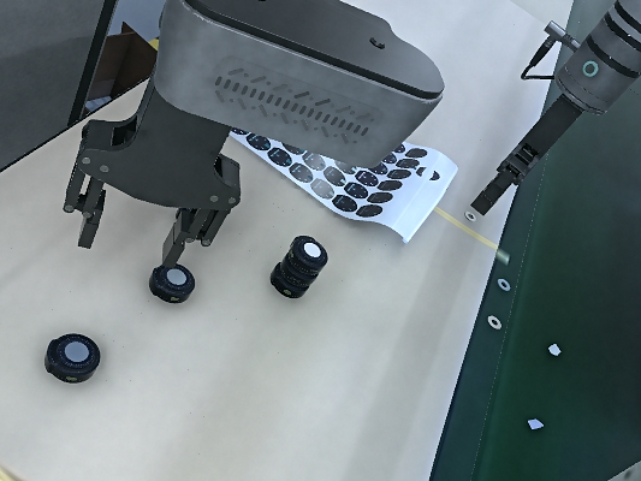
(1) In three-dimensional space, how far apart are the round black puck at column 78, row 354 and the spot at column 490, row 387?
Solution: Straight line: 33.6 centimeters.
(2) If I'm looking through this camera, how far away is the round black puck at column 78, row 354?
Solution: About 41.5 centimeters.
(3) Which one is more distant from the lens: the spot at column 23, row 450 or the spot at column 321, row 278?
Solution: The spot at column 321, row 278 is the more distant one.
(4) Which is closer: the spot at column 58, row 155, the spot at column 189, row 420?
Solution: The spot at column 189, row 420 is closer.
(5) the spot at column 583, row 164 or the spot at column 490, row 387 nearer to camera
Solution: The spot at column 490, row 387 is the nearer one.
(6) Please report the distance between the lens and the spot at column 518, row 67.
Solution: 111.2 centimeters from the camera.
